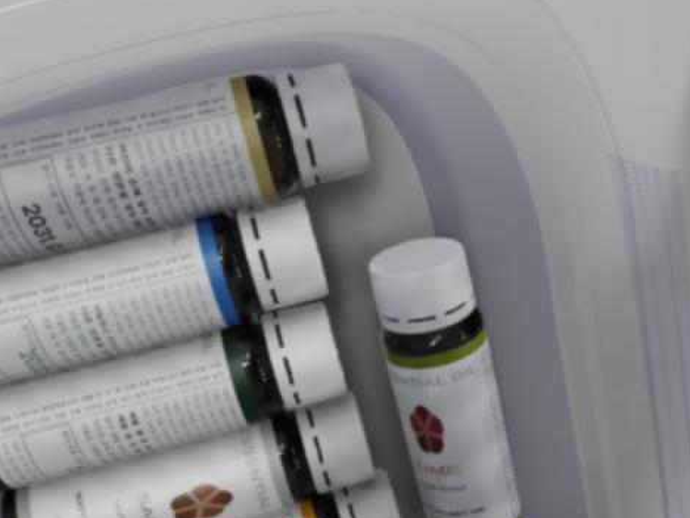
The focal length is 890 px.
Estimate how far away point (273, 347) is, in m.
0.185
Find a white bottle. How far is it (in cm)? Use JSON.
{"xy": [435, 380], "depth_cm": 19.4}
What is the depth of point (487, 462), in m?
0.207
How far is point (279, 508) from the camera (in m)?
0.202
